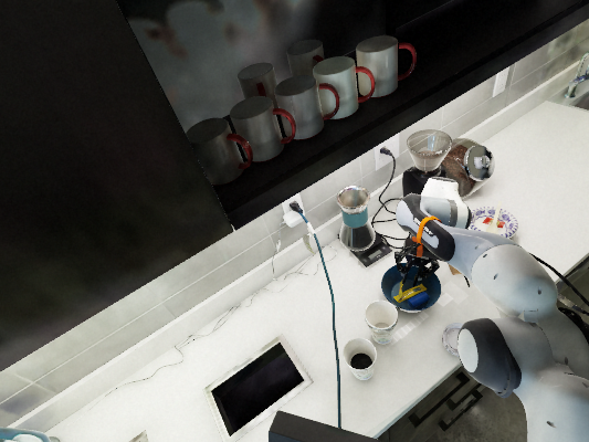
What is the Euclidean distance between the mug at <387, 76> and the glass coffee carafe at <356, 238>? Use a full sentence. The distance from the mug at <387, 76> to the glass coffee carafe at <356, 238> is 62.5 centimeters.
What's the as-the-crow-flies distance from the point at <387, 137> to the drawer at <456, 374>? Use a full sentence. A straight line from the point at <387, 137> to the drawer at <456, 374> would be 76.2 centimeters long.
At what distance from the camera does the glass coffee carafe at <356, 238> appear? Use a full sentence. The image puts the glass coffee carafe at <356, 238> at a depth of 120.8 centimeters.
Can you estimate how far the point at <266, 396> is from the point at <213, 109>? Use a full sentence. Between the point at <213, 109> and the point at <266, 396>, the distance is 112.0 centimeters.
From the camera, how far is the point at <60, 39>? Use a full sentence. The z-distance from the camera to the point at <60, 39> is 33.9 centimeters.
From the viewpoint of this shot, is the mug at <387, 76> under 200 centimeters away? Yes.
